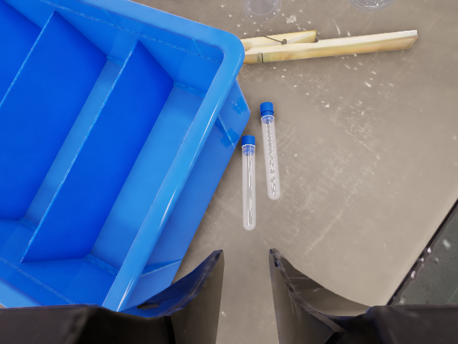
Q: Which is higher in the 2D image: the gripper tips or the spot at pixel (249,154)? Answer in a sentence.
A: In the 2D image, the spot at pixel (249,154) appears higher than the gripper tips.
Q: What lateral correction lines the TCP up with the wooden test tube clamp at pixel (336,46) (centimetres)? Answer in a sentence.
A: The arm's lateral step to align the jaws with the wooden test tube clamp is 8.6 cm to the right.
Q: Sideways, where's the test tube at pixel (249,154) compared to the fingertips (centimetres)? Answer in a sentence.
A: I need to move sideways to line up with the test tube at pixel (249,154), and the move is 0.4 cm to the right.
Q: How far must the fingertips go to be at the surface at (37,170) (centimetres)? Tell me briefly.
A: Distance from the fingertips to the surface at (37,170): 22.4 cm.
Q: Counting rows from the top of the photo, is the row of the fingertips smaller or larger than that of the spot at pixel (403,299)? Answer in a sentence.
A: The row number is smaller for the fingertips.
